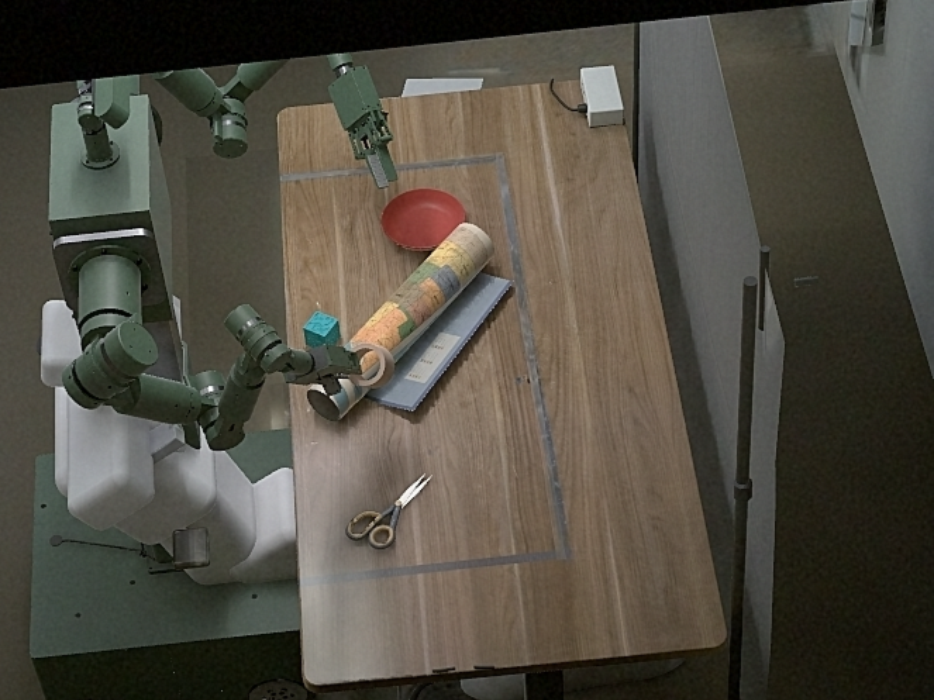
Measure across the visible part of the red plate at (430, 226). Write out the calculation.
Actual size ≈ 15.4 cm
Edges: (395, 242), (447, 193)
Size in the image = sqrt((447 - 395)^2 + (242 - 193)^2) = 71 px
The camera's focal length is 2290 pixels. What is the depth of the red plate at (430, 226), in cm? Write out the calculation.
Depth = focal length * actual size / size in the image = 2290 * 15.4 / 71 = 496.7 cm
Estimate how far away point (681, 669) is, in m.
4.942
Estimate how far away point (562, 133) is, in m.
4.814
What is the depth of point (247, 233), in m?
5.914
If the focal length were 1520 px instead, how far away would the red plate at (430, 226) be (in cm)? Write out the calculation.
Depth = focal length * actual size / size in the image = 1520 * 15.4 / 71 = 329.7 cm
